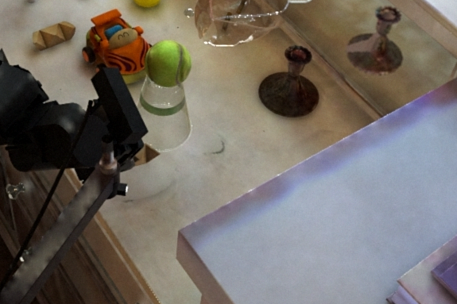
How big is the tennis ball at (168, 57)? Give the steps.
True span: about 6.3 cm
Opposite edges: (168, 40), (168, 87)
Span in pixels = 87 - 40 = 47 px
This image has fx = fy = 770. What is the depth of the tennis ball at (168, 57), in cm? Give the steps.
Distance from the camera = focal length * true span / span in pixels = 770 * 6.3 / 47 = 103.2 cm
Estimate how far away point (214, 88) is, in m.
1.216
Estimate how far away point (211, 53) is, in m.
1.267
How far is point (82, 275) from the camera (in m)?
1.368
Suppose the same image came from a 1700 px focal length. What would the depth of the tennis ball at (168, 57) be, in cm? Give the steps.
Distance from the camera = focal length * true span / span in pixels = 1700 * 6.3 / 47 = 227.9 cm
